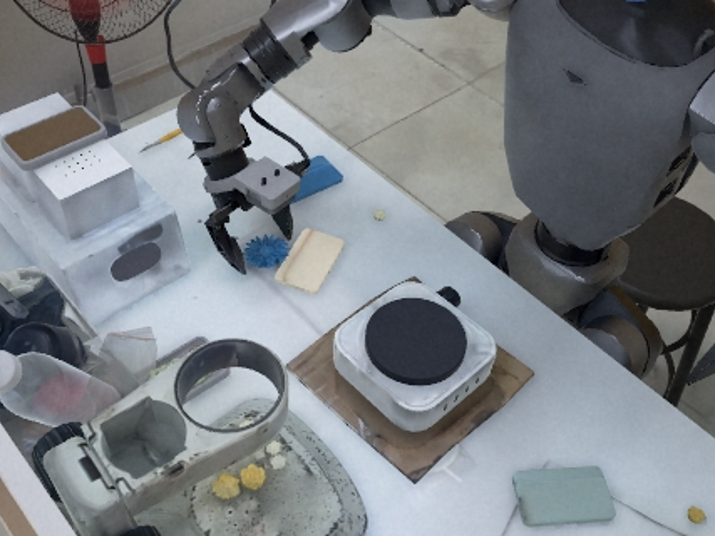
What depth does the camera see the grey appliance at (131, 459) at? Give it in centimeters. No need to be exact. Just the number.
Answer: 60
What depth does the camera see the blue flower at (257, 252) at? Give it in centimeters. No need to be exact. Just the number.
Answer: 97
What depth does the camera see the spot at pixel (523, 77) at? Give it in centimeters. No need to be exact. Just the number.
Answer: 80
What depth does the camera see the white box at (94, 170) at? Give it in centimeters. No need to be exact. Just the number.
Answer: 85
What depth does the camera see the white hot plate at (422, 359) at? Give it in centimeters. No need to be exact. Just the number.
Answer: 81
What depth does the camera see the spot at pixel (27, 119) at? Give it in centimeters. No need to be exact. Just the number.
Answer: 90
